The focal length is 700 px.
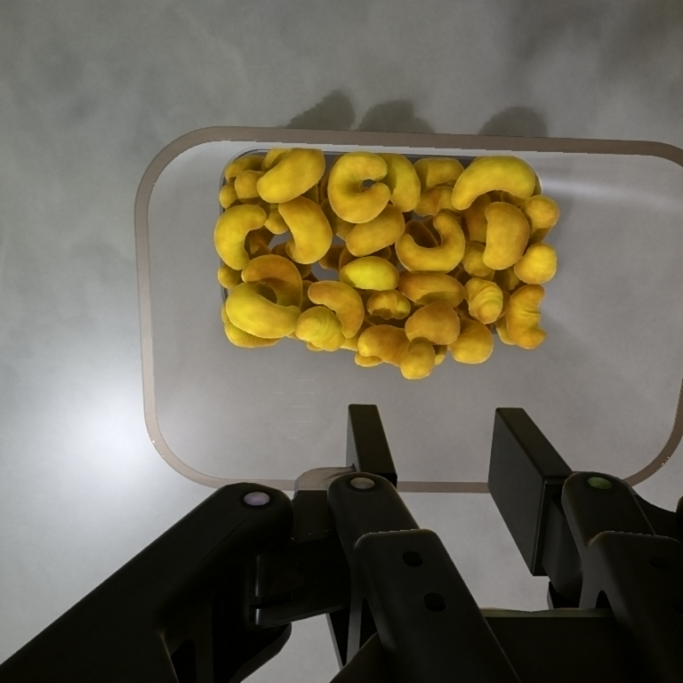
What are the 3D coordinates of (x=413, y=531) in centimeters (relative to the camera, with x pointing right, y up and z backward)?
(1.0, -2.7, -9.9)

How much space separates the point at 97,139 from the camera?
0.32 meters

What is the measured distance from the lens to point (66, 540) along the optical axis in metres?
0.38

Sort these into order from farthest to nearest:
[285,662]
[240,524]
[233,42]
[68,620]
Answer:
[285,662] > [233,42] > [240,524] > [68,620]

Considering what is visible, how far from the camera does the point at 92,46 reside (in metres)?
0.31

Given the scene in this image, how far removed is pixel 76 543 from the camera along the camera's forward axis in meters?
0.38

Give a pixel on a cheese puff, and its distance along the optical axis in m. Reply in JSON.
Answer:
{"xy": [436, 321], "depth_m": 0.285}

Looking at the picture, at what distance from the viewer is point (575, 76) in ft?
1.05

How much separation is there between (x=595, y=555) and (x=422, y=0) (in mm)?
274

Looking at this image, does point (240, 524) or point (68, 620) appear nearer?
point (68, 620)

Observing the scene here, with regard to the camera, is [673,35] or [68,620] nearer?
[68,620]

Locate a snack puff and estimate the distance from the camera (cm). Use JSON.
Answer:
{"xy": [508, 181], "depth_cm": 28.9}

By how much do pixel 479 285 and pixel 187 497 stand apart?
19.2cm

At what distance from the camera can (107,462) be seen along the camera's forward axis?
36.6 centimetres

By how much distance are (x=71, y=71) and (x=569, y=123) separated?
0.746ft

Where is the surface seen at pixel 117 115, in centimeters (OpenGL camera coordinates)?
(-10.1, 10.3, -31.6)

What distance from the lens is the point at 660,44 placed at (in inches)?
12.44

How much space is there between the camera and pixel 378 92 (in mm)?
318

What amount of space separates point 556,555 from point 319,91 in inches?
9.72
